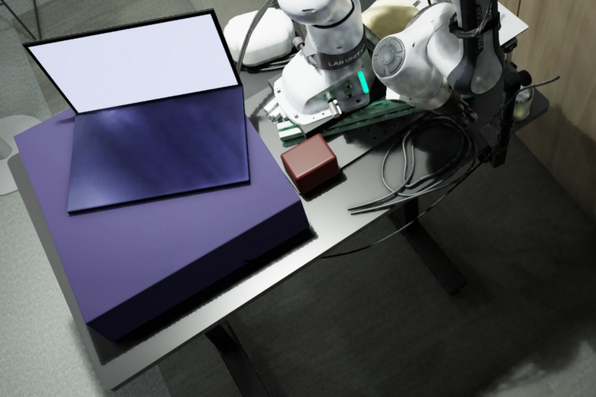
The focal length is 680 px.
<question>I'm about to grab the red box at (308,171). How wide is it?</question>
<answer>Looks like 0.10m.</answer>
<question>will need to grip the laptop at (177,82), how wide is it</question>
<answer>It measures about 0.36m.</answer>
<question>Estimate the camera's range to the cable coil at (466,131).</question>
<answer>It's roughly 1.43m from the lens.</answer>
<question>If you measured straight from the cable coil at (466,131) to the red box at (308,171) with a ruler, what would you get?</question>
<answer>I'd say 0.35m.</answer>
